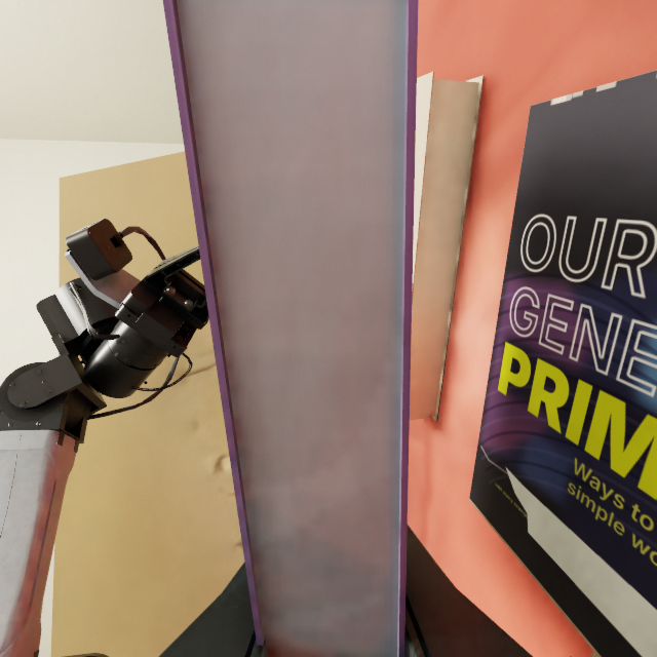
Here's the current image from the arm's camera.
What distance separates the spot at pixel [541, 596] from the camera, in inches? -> 8.8 inches
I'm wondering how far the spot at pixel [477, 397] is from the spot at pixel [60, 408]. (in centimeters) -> 35.5 centimeters
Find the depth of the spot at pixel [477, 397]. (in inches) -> 10.5 inches
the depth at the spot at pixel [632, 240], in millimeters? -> 136 millimeters
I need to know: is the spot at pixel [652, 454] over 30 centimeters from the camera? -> No
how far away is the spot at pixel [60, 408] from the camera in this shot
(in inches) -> 14.6 inches
